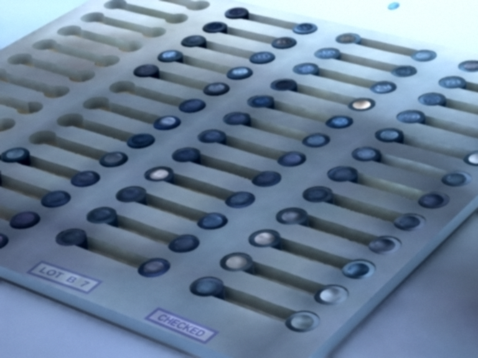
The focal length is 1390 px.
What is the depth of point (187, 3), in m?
0.64
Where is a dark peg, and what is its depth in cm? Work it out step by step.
Pixel: (22, 220)
Edge pixels: (9, 222), (40, 217)
Size in the image = √((40 − 9)² + (222 − 217)²) = 31 px
Real size ≈ 1.1 cm
Distance = focal length × real size ÷ size in the image = 1390 × 1.1 ÷ 31 = 49.3 cm
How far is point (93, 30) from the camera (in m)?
0.62
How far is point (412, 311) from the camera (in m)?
0.43
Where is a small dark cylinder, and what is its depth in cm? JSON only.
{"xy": [19, 155], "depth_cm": 52.2}
